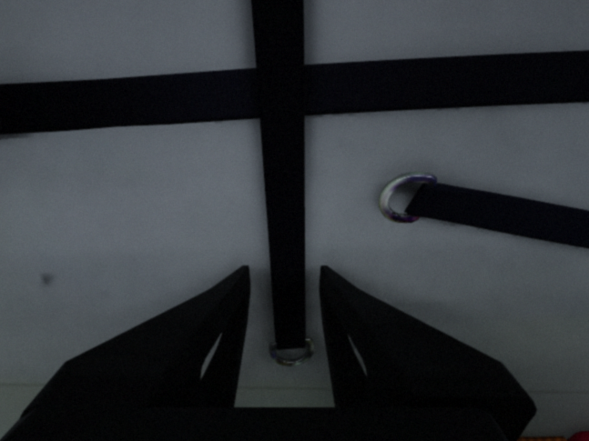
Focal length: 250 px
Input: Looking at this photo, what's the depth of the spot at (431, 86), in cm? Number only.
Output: 9.7
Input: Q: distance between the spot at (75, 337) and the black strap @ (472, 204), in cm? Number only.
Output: 20.9
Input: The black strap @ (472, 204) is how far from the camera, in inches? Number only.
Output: 4.3
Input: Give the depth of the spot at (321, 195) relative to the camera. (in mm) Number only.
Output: 110
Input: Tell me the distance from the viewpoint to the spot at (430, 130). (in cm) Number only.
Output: 10.3
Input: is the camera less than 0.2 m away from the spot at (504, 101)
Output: Yes
